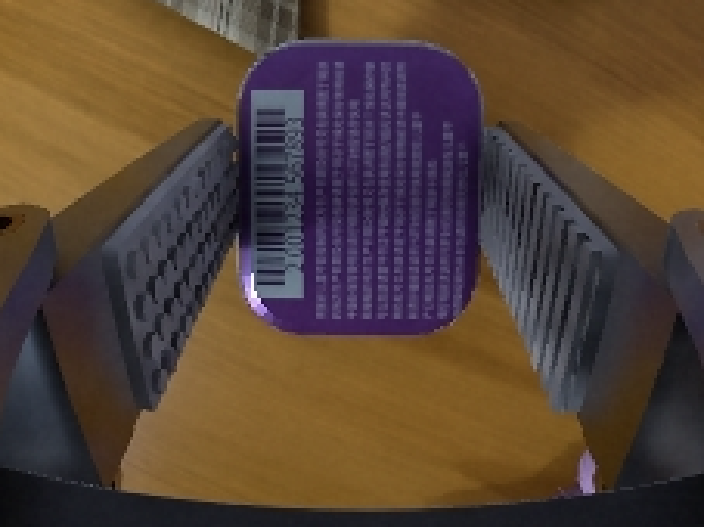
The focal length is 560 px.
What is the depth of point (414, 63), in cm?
9.8
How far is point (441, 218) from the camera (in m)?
0.100
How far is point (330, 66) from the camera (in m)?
0.098
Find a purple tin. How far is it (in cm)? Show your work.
Pixel: (317, 122)
Endpoints: (359, 41), (359, 334)
Apparent size = 334 - 41 = 293 px
True size ≈ 5.4 cm
Distance from the camera = focal length × true size / apparent size = 560 × 5.4 / 293 = 10.3 cm
